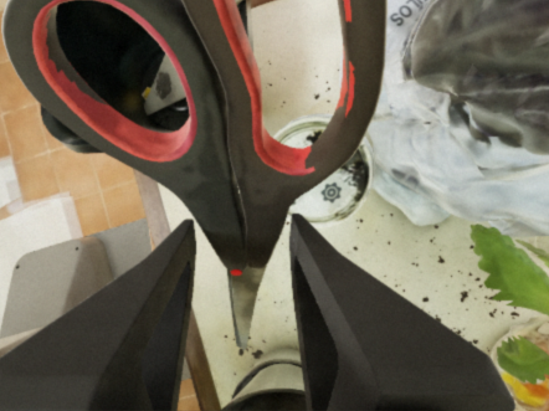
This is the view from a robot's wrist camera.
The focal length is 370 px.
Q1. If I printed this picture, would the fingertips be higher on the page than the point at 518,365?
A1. Yes

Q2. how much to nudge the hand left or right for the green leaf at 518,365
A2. Right by 18.6 cm

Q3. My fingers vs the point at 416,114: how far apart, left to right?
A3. Right by 13.6 cm

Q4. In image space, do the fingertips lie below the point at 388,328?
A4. No

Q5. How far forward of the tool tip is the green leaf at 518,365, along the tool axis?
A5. Approximately 3.4 cm

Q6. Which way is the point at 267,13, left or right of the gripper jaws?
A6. Right

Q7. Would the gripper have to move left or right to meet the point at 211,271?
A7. Left

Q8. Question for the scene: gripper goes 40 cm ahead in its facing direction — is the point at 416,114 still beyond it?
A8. No

